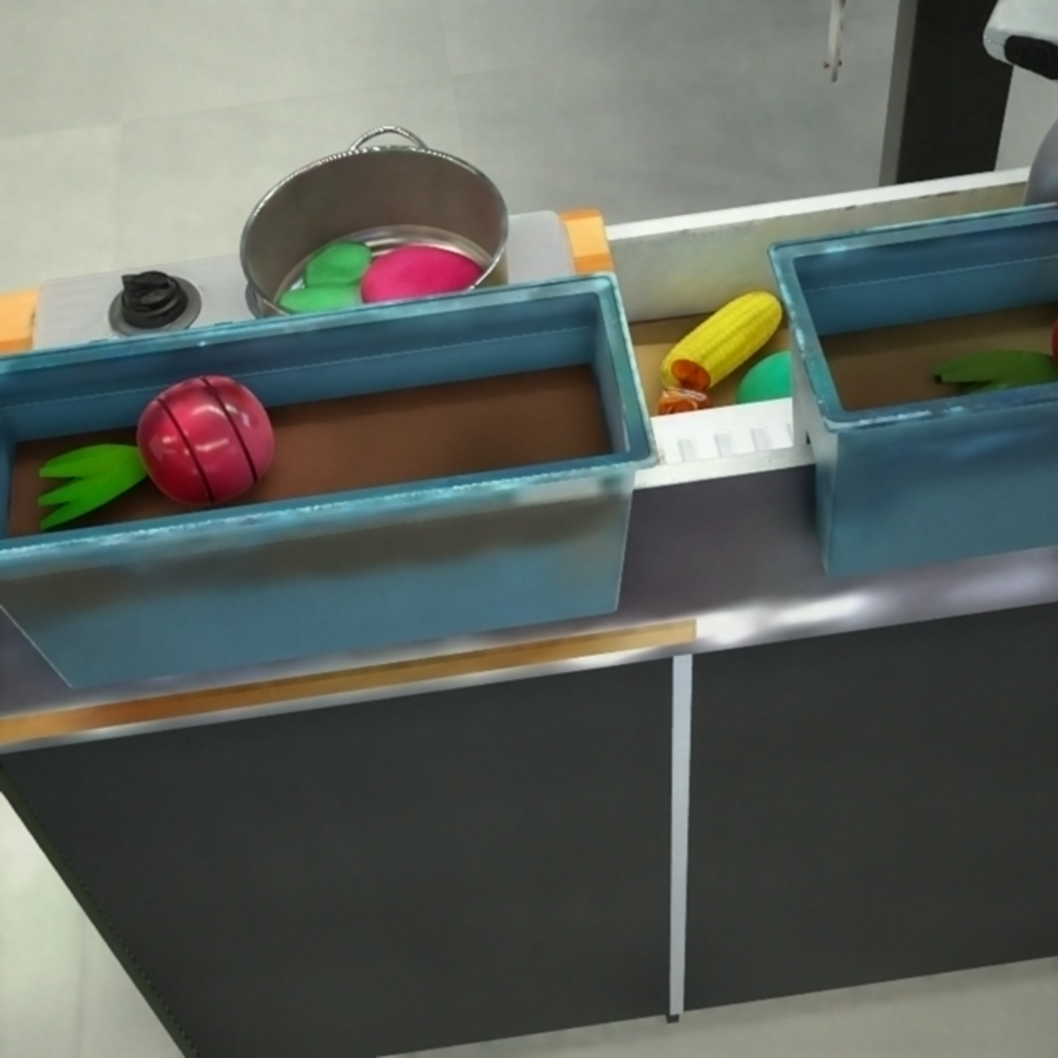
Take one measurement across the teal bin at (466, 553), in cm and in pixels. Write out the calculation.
Actual size ~ 14.1 cm
Edge pixels: (298, 314), (345, 650)
Size in the image = sqrt((345 - 298)**2 + (650 - 314)**2) = 339 px
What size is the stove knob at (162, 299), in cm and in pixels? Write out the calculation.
Actual size ~ 3.6 cm
Edge pixels: (121, 299), (188, 299)
Size in the image = 188 - 121 = 67 px
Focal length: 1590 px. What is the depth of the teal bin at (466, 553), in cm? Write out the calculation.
Distance from the camera = focal length * actual size / size in the image = 1590 * 14.1 / 339 = 66.1 cm
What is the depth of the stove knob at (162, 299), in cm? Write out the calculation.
Distance from the camera = focal length * actual size / size in the image = 1590 * 3.6 / 67 = 85.4 cm
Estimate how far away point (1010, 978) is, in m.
1.201
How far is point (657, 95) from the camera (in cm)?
188.0
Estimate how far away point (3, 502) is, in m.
0.626
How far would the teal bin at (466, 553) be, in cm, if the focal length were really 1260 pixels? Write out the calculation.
Distance from the camera = focal length * actual size / size in the image = 1260 * 14.1 / 339 = 52.4 cm
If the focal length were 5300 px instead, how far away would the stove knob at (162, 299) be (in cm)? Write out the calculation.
Distance from the camera = focal length * actual size / size in the image = 5300 * 3.6 / 67 = 284.8 cm
